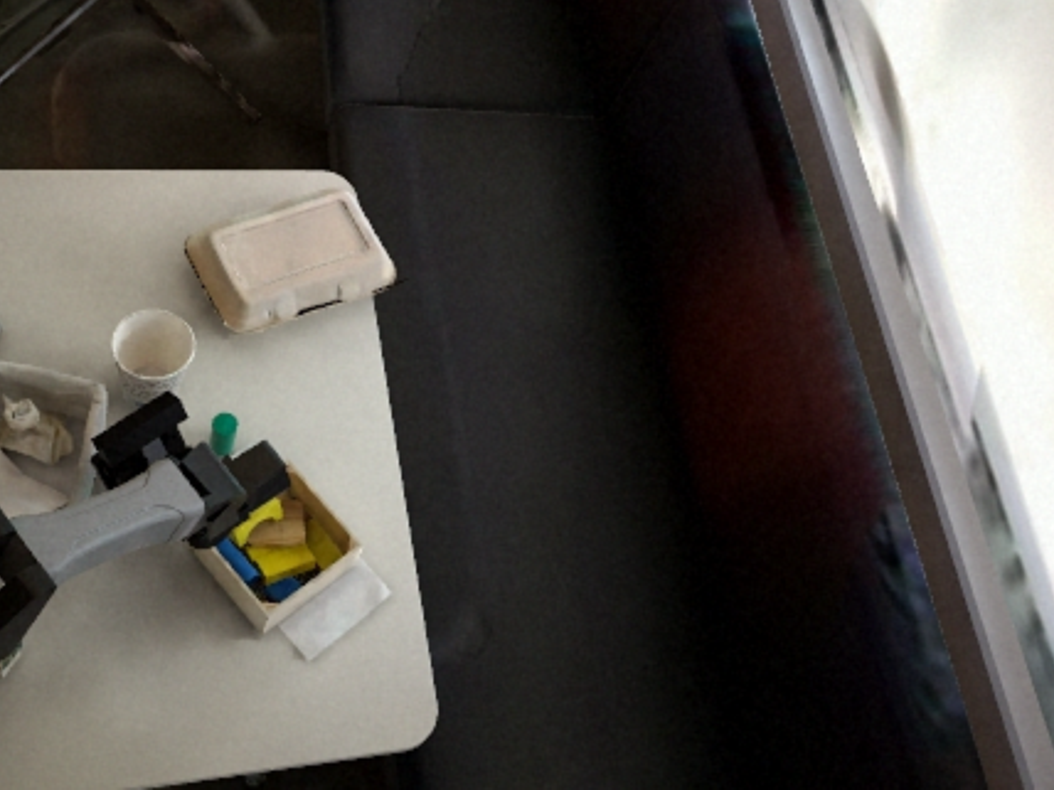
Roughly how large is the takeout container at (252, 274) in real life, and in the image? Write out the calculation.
True size ≈ 21.9 cm
Edges: (202, 288), (374, 232)
Apparent size = √((374 − 202)² + (288 − 232)²) = 181 px
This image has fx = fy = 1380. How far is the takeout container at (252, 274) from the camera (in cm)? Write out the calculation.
Depth = focal length × true size / apparent size = 1380 × 21.9 / 181 = 167.0 cm
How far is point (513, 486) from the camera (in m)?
1.972
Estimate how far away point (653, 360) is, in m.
2.145
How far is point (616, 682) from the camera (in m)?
1.866
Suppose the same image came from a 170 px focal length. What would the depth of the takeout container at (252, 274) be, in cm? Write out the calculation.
Depth = focal length × true size / apparent size = 170 × 21.9 / 181 = 20.6 cm
